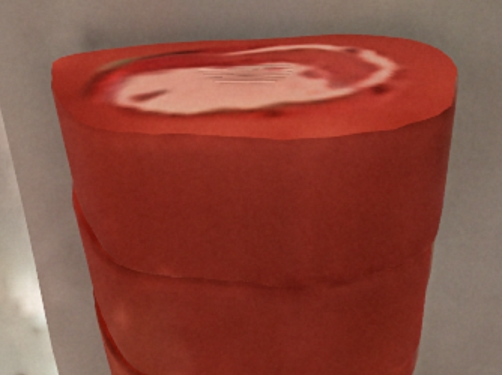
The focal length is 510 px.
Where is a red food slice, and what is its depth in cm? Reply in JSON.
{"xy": [281, 140], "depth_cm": 8.1}
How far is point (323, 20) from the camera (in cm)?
14.4
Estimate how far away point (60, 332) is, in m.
0.187
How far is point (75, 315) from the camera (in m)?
0.185
